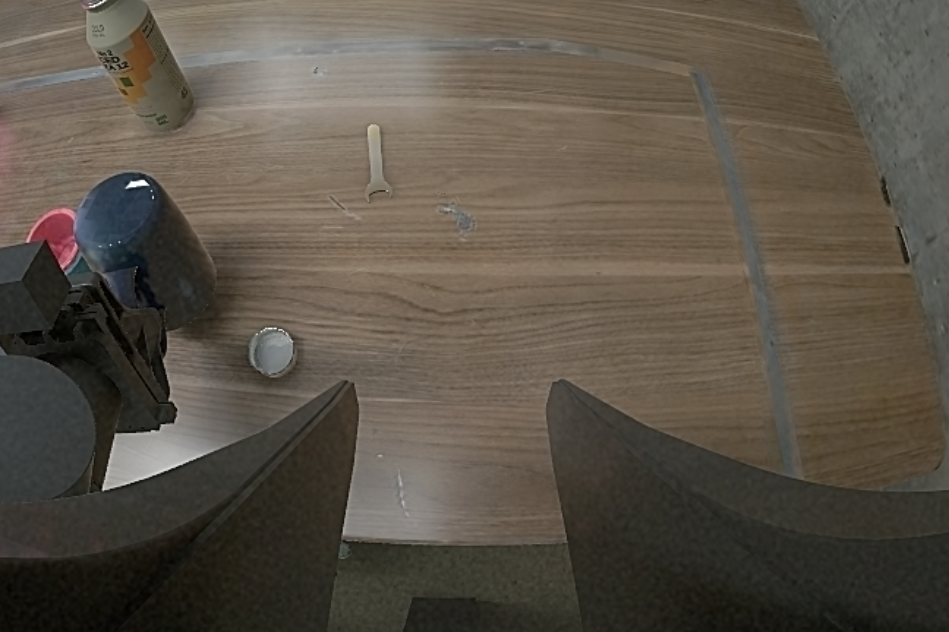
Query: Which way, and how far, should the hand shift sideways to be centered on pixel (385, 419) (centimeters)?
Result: I'd say 4.5 centimeters to the left.
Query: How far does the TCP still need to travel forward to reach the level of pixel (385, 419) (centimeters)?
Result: It's 15.2 centimeters.
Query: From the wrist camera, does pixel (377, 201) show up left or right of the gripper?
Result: For pixel (377, 201), it's left.
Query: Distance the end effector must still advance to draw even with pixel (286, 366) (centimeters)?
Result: 18.6 centimeters or so.
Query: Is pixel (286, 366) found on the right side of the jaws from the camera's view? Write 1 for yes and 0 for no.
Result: 0
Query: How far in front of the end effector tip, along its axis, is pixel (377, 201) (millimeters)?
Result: Roughly 322 millimeters ahead of the tips.
